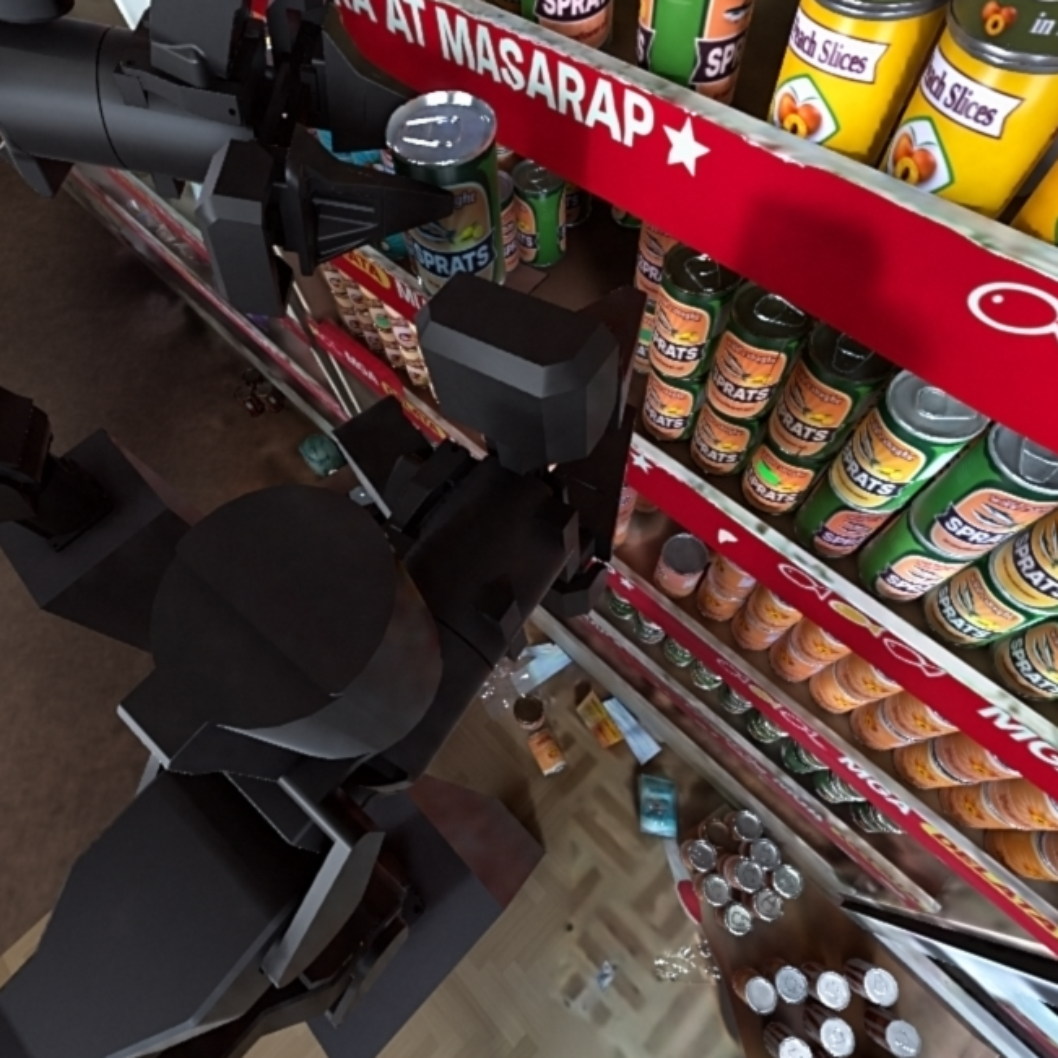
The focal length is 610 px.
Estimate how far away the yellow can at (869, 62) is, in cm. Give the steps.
Real span ~ 5.1 cm
Edges: (793, 29), (913, 81)
Apparent span = sqrt((913 - 793)**2 + (81 - 29)**2) = 131 px
Distance = focal length * real span / apparent span = 610 * 5.1 / 131 = 23.7 cm
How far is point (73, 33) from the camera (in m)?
0.263
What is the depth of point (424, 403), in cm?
91.9
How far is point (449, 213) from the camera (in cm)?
30.0
